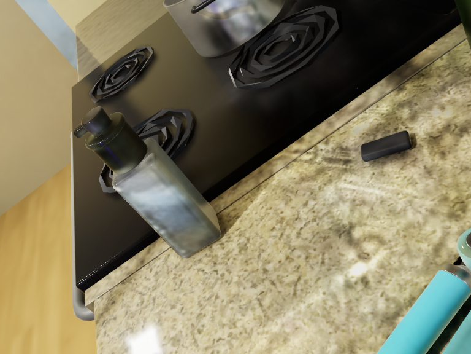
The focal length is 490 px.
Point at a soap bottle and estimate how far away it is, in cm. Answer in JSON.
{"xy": [152, 185], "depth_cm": 48.2}
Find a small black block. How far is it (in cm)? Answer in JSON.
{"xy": [387, 147], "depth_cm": 46.3}
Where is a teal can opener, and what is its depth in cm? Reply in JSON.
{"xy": [468, 261], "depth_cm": 30.9}
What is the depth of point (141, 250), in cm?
60.6
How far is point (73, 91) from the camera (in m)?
1.223
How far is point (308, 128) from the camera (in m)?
0.569
